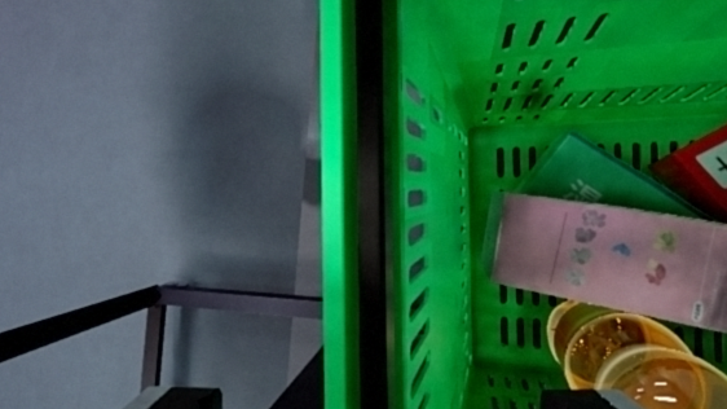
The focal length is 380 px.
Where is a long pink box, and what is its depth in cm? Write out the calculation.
Pixel: (684, 265)
Endpoints: (624, 310), (642, 209)
Apparent span = √((642 − 624)² + (310 − 209)²) = 103 px
Actual span ≈ 5.1 cm
Depth = focal length × actual span / apparent span = 380 × 5.1 / 103 = 18.8 cm
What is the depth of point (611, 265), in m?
0.191
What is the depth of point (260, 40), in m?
1.121
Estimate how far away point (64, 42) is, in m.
1.294
